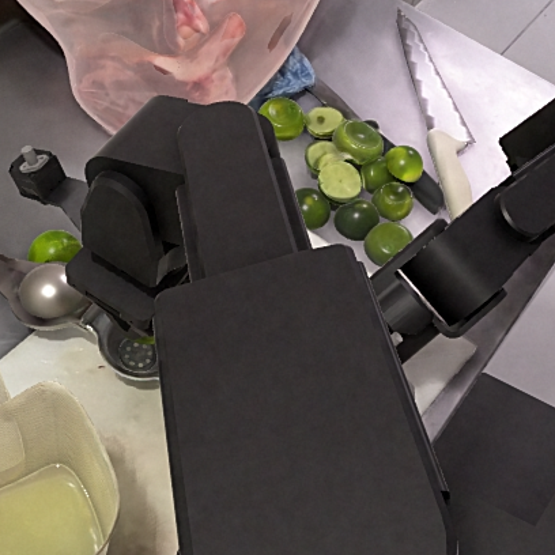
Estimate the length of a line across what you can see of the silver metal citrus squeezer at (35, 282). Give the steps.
Real size ≈ 5.1 cm
Edges: (16, 318), (46, 262)
Apparent size = sqrt((46 - 16)^2 + (318 - 262)^2) = 64 px
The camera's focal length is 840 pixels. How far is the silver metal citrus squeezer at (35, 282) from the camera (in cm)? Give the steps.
Distance = focal length * real size / apparent size = 840 * 5.1 / 64 = 66.9 cm
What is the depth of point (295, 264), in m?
0.323
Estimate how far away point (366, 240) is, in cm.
79.5
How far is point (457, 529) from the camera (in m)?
0.263
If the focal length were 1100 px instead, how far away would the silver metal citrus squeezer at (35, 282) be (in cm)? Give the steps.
Distance = focal length * real size / apparent size = 1100 * 5.1 / 64 = 87.7 cm
